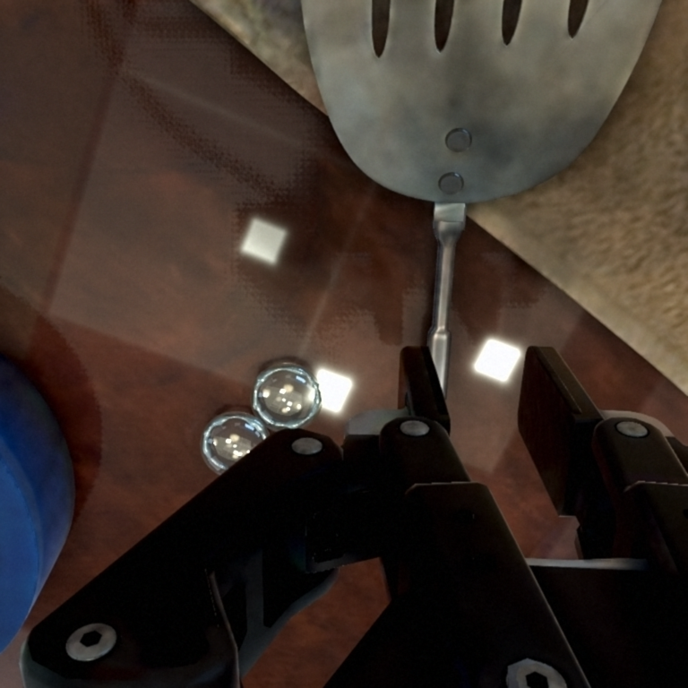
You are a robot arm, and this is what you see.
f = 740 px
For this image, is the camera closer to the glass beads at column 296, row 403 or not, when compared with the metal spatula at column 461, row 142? no
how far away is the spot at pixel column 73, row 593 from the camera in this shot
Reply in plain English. It's about 9 inches away.
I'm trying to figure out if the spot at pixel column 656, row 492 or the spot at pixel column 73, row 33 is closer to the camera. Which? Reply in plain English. It's the spot at pixel column 656, row 492.
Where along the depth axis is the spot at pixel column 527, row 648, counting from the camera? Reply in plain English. About 3 inches.
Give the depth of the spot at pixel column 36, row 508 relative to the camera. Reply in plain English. 7 inches.
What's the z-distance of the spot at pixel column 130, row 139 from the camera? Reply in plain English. Estimated at 7 inches.
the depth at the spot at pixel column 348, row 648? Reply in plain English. 9 inches from the camera.
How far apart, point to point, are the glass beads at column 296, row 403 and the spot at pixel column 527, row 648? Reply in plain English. It comes to 5 inches.
